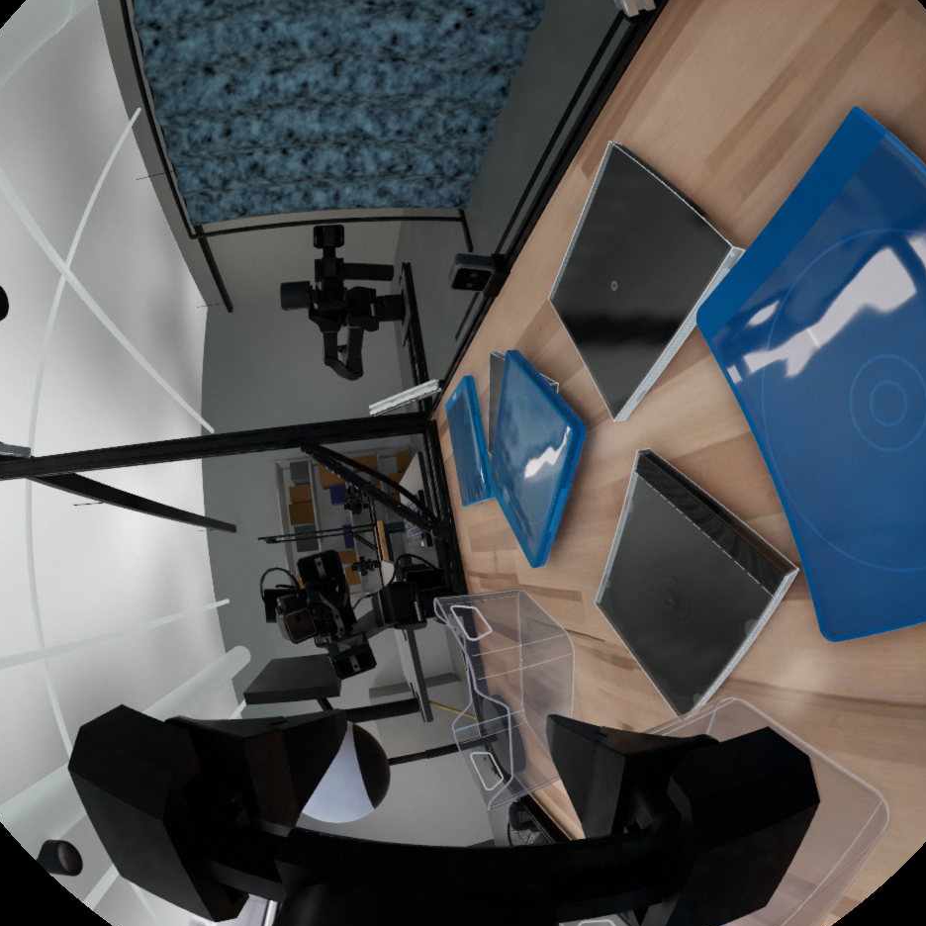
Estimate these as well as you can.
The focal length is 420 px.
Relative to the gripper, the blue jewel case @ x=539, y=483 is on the right.
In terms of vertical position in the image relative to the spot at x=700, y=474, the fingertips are further down.
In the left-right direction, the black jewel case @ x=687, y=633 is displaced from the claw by 139 millimeters right.
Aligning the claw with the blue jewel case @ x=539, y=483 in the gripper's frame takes 69 millimeters right and 100 millimeters up.
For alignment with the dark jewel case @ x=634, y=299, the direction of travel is right.
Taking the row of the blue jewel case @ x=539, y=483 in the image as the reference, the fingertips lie below it.
